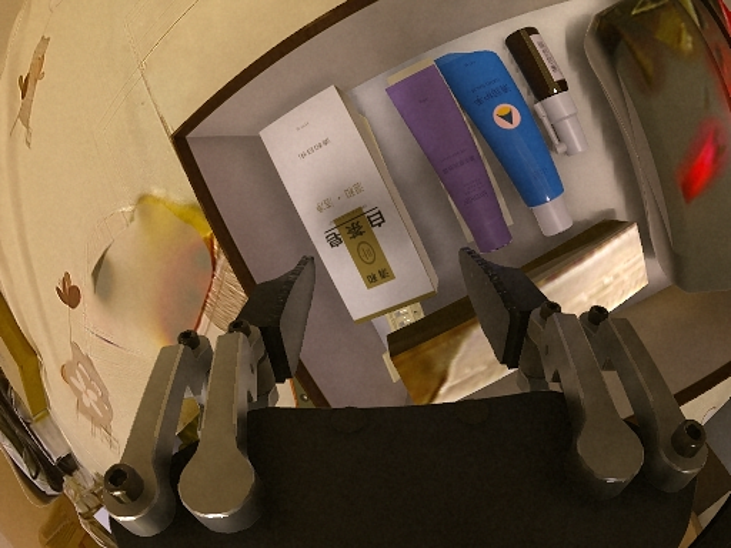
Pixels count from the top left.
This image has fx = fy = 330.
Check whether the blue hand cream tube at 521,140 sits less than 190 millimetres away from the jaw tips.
Yes
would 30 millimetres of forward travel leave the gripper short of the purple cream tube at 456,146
Yes
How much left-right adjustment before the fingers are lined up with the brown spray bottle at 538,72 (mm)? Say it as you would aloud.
Ninety-nine millimetres right
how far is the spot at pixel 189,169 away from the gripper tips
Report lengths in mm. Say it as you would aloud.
One hundred seven millimetres
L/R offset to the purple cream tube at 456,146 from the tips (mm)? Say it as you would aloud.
Forty-three millimetres right
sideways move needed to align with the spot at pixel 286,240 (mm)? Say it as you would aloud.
Fifty-eight millimetres left
